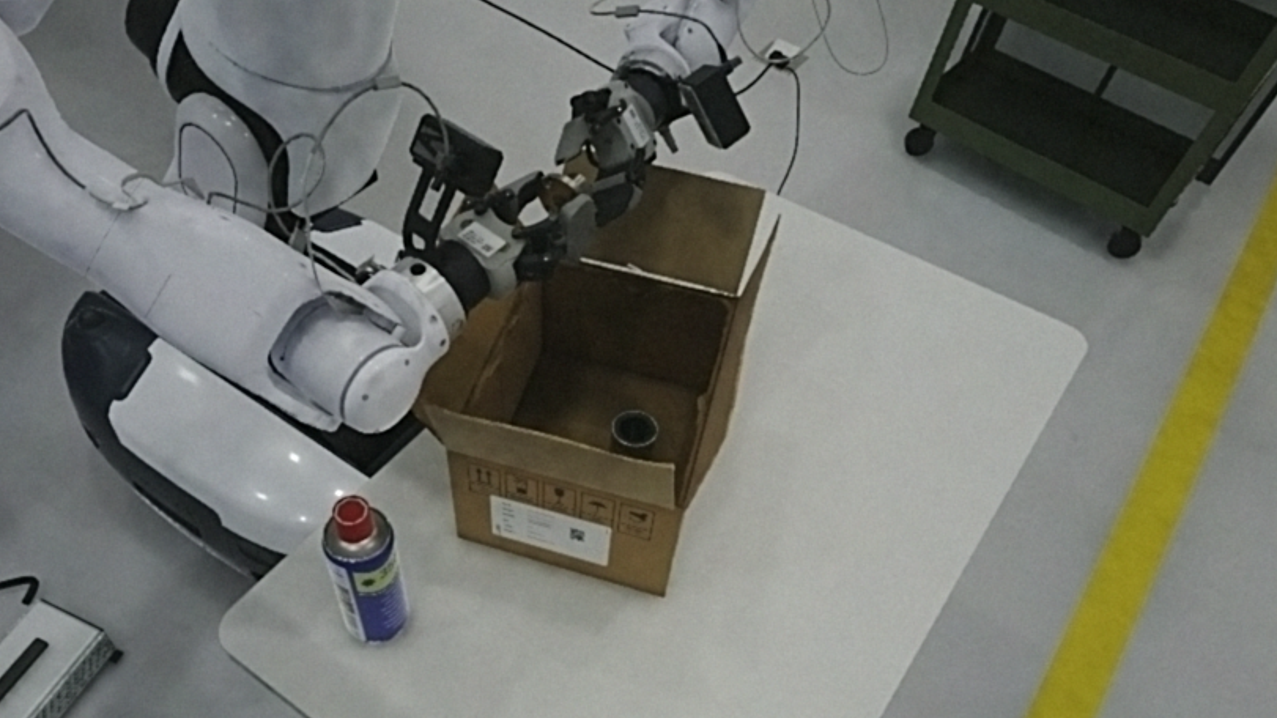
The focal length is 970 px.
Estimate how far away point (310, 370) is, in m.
0.724
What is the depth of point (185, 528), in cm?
154.4
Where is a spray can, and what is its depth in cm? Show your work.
Location: (375, 559)
Opposite edges: (334, 585), (401, 569)
Span in the image = sqrt((401 - 334)^2 + (585 - 569)^2) = 69 px
True span: about 6.4 cm
Distance from the camera = focal length * true span / span in the image = 970 * 6.4 / 69 = 90.0 cm
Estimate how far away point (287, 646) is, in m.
0.982
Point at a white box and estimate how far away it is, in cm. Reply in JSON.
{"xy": [41, 680], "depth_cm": 148.0}
